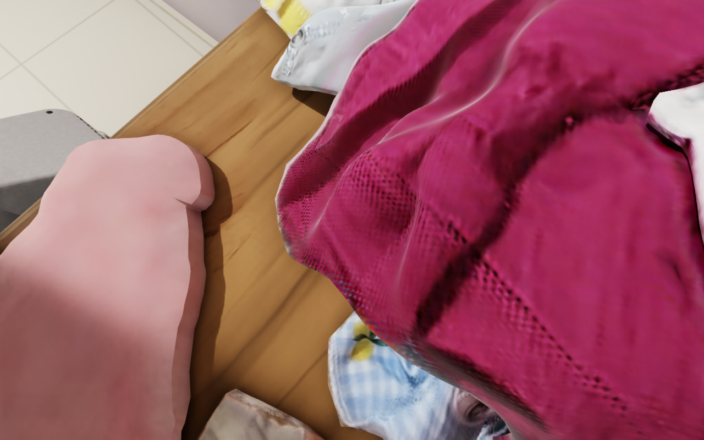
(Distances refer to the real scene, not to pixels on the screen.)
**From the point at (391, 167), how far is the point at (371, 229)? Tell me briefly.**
It's about 1.4 centimeters.

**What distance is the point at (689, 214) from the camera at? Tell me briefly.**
The point at (689, 214) sits about 4.7 centimeters away.

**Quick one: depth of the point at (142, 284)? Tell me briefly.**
12.0 centimeters, roughly.

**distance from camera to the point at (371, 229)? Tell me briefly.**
Looks like 7.3 centimeters.

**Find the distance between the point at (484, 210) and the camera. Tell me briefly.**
Around 5.4 centimeters.

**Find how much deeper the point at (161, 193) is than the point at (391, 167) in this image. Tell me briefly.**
My estimate is 5.9 centimeters.

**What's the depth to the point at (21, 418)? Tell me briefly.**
The point at (21, 418) sits about 10.7 centimeters away.

